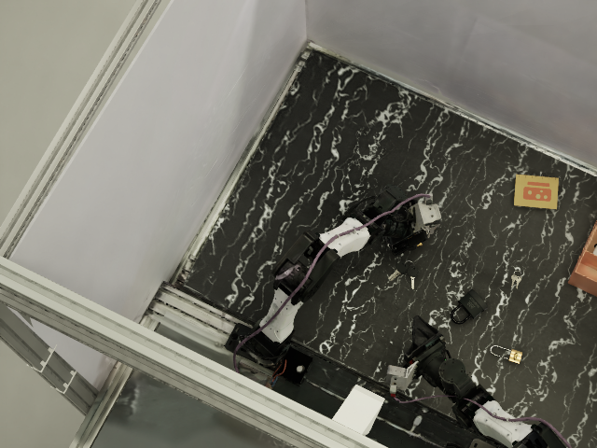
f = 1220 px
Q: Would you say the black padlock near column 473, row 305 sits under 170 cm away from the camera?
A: No
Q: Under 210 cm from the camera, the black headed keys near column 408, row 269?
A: No
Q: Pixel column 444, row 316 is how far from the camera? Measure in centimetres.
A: The depth of pixel column 444, row 316 is 290 cm.
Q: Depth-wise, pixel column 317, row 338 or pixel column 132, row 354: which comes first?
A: Between pixel column 317, row 338 and pixel column 132, row 354, the one more in the foreground is pixel column 132, row 354.
